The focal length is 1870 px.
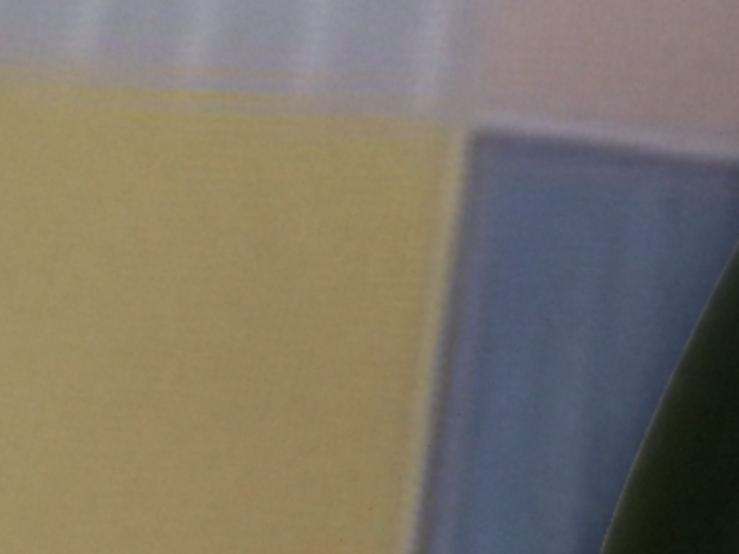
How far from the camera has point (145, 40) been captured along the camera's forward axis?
0.213 meters

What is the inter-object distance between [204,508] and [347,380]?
0.020 metres

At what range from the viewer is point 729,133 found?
20.9cm

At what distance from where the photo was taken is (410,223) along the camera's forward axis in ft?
0.669

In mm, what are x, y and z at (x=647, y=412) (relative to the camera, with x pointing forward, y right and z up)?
(196, 29, -14)

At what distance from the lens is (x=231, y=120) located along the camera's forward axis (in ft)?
0.685

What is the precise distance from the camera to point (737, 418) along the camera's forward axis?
0.521 ft

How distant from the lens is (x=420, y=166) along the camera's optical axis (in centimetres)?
20.7

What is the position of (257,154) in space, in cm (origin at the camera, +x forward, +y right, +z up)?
(20.7, -1.2, 1.4)

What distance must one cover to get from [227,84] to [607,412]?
5.6 cm

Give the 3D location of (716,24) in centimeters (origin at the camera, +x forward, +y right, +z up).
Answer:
(21.4, 4.0, 2.9)

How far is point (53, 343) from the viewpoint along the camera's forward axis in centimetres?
19.8

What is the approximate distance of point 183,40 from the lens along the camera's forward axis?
0.213 meters

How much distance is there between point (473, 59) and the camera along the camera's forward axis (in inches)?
8.35
